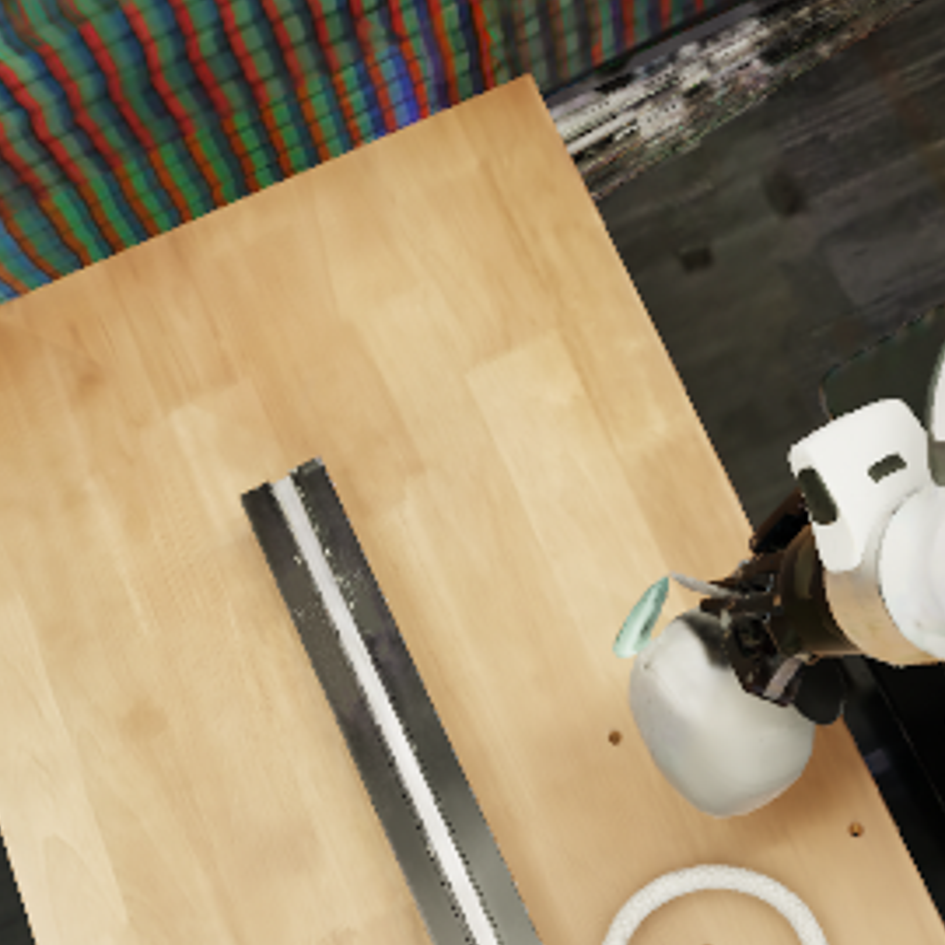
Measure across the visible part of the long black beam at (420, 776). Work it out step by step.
Actual size ≈ 6.6 cm
Edge pixels: (371, 799), (458, 760)
Apparent size = √((458 − 371)² + (799 − 760)²) = 95 px
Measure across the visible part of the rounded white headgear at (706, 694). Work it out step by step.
Actual size ≈ 13.7 cm
Edge pixels: (616, 634), (808, 762)
Apparent size = √((808 − 616)² + (762 − 634)²) = 231 px
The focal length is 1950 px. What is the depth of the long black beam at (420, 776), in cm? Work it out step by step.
Depth = focal length × actual size / apparent size = 1950 × 6.6 / 95 = 135.5 cm
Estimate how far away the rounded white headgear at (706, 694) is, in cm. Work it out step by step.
Depth = focal length × actual size / apparent size = 1950 × 13.7 / 231 = 115.6 cm
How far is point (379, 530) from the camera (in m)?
1.473
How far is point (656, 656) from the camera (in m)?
1.175
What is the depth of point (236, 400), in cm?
152.9
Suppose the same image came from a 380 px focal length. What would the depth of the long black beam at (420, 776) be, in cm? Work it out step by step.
Depth = focal length × actual size / apparent size = 380 × 6.6 / 95 = 26.4 cm
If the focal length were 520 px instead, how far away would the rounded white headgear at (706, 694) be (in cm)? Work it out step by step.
Depth = focal length × actual size / apparent size = 520 × 13.7 / 231 = 30.8 cm
